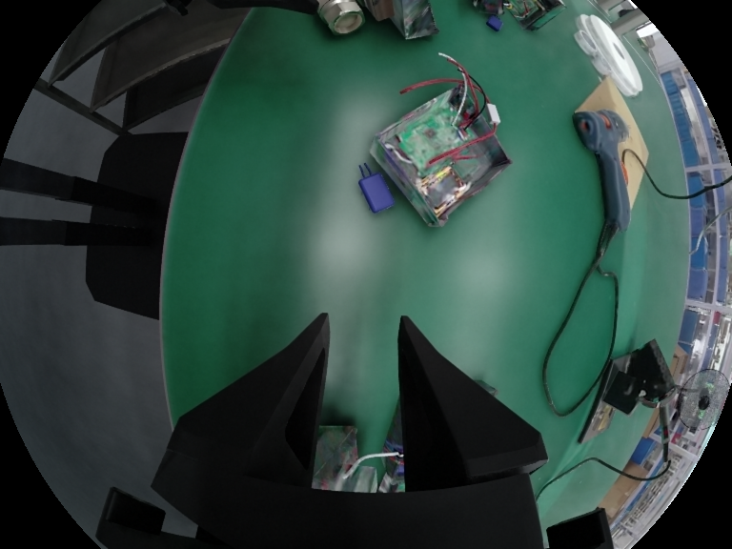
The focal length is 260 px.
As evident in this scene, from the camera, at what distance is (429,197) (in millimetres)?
188

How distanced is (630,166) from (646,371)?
1.105 feet

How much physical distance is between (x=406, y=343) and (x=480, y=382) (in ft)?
0.550

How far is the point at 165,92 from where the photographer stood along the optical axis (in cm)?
64.4

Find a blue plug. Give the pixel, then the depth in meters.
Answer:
(377, 192), 0.180 meters

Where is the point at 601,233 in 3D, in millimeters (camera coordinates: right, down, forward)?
(294, -51, 232)

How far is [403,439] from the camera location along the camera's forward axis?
0.283 ft

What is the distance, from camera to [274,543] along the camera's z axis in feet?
0.079

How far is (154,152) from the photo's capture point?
59.3 cm

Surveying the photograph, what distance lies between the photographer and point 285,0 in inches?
3.54

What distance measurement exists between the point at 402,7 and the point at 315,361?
0.250 m

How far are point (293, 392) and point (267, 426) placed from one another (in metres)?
0.017

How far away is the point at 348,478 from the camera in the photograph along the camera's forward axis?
14.8cm

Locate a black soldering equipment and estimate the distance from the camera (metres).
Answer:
(649, 356), 0.234 metres

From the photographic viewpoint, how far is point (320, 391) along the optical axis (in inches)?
3.68

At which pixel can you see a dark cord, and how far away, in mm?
(544, 373), 229 mm

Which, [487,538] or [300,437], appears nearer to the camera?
[487,538]

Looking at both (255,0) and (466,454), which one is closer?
(466,454)

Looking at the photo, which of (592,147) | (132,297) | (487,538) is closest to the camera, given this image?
(487,538)

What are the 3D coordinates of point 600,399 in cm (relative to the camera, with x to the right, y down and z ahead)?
(37.0, 19.8, 26.2)
